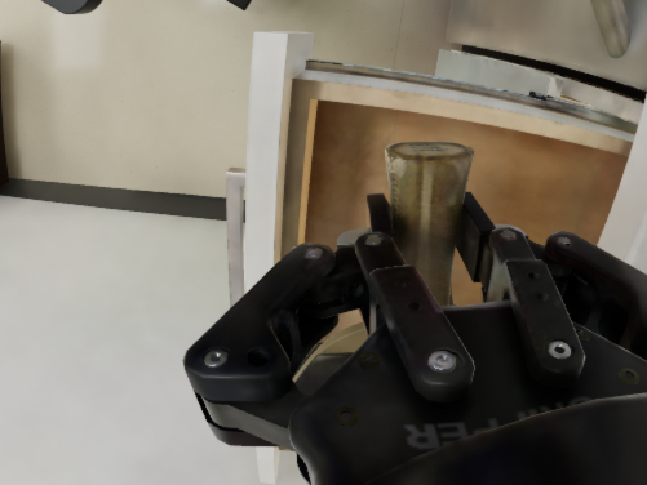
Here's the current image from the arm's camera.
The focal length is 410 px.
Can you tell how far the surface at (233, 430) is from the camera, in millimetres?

88 millimetres

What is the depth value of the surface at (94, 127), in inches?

41.5 inches

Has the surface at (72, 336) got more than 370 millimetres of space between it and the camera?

Yes

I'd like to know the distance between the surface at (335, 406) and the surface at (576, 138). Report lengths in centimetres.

25.9 centimetres

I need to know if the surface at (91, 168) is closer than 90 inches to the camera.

Yes

